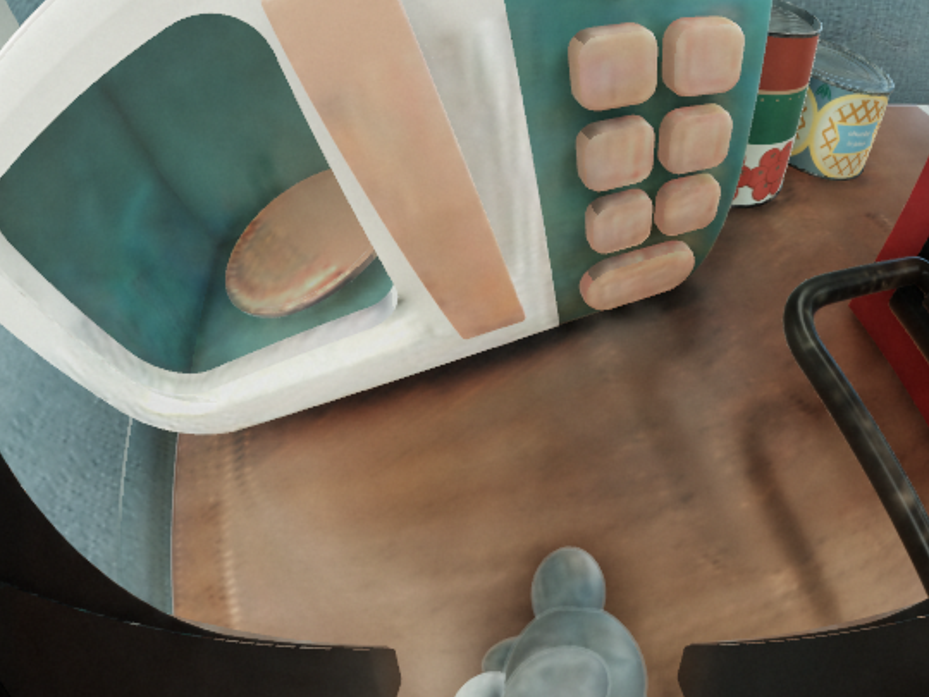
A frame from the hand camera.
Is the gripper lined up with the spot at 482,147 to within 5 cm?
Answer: Nope.
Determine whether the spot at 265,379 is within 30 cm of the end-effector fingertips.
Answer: Yep.
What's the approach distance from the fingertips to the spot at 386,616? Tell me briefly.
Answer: 2.9 cm along the approach axis.
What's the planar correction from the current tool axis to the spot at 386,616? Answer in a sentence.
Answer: You'd move 4.5 cm left and 1.1 cm down.
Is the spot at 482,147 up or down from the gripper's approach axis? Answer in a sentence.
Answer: It's up.
